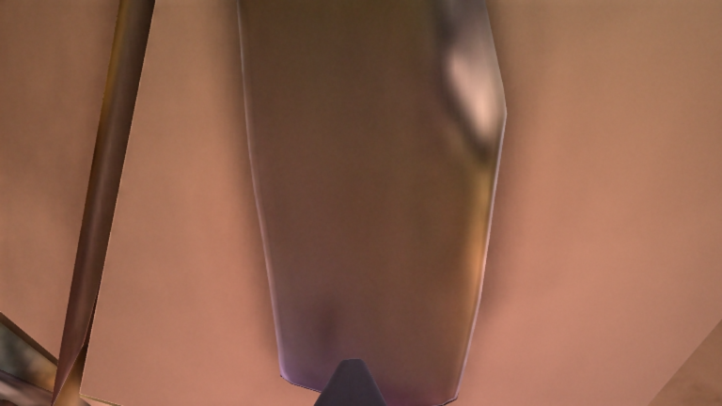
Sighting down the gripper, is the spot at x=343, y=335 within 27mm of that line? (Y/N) N
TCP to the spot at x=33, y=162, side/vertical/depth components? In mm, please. 137mm to the left, then 4mm up, then 127mm forward
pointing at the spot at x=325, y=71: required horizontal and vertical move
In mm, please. 9mm to the left, then 51mm up
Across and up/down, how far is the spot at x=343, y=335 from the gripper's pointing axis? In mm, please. 5mm to the left, then 54mm down
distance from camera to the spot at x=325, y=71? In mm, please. 170mm
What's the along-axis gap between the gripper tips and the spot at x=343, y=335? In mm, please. 86mm
